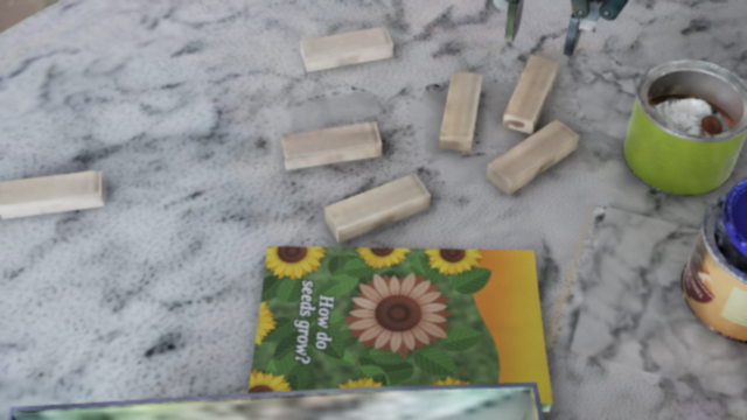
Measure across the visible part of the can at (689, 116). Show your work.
Physical size ~ 10.6 cm
Opposite edges: (668, 195), (705, 62)
Size in the image = sqrt((705 - 668)**2 + (195 - 62)**2) = 138 px
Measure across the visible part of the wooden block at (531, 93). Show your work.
Physical size ~ 2.6 cm
Opposite edges: (516, 87), (546, 100)
Size in the image = sqrt((546 - 516)**2 + (100 - 87)**2) = 33 px
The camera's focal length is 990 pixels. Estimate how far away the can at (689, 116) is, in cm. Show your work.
Distance = focal length * physical size / size in the image = 990 * 10.6 / 138 = 76.0 cm
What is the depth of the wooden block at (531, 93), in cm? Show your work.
Distance = focal length * physical size / size in the image = 990 * 2.6 / 33 = 78.0 cm
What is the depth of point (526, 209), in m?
0.733
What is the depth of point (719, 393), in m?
0.634
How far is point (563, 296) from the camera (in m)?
0.683
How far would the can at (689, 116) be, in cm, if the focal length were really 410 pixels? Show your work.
Distance = focal length * physical size / size in the image = 410 * 10.6 / 138 = 31.5 cm
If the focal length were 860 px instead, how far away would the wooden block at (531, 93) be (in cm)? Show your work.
Distance = focal length * physical size / size in the image = 860 * 2.6 / 33 = 67.8 cm
